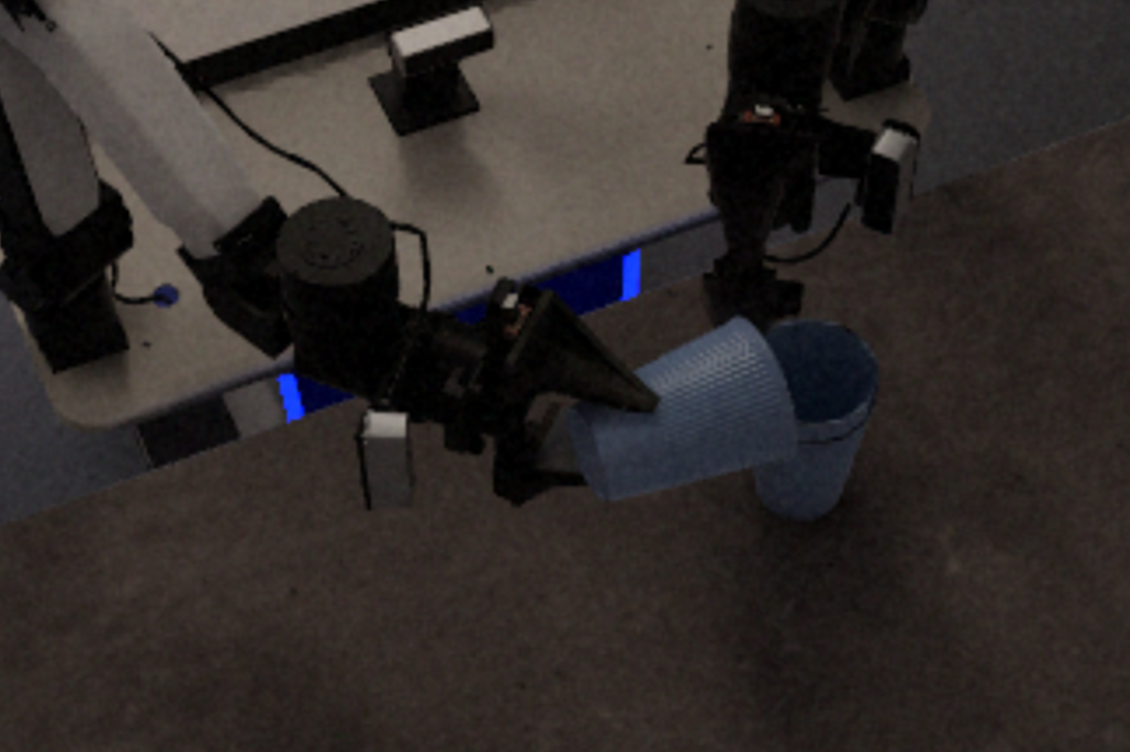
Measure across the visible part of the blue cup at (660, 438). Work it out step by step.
Real size ≈ 12.2 cm
Opposite edges: (584, 477), (783, 377)
Apparent size = √((783 - 584)² + (477 - 377)²) = 223 px
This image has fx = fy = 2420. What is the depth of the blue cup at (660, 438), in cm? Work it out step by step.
Depth = focal length · real size / apparent size = 2420 · 12.2 / 223 = 132.4 cm
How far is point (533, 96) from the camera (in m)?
1.772
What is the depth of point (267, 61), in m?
1.778
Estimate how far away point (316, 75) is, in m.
1.782
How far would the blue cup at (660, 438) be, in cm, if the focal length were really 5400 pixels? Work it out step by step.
Depth = focal length · real size / apparent size = 5400 · 12.2 / 223 = 295.4 cm
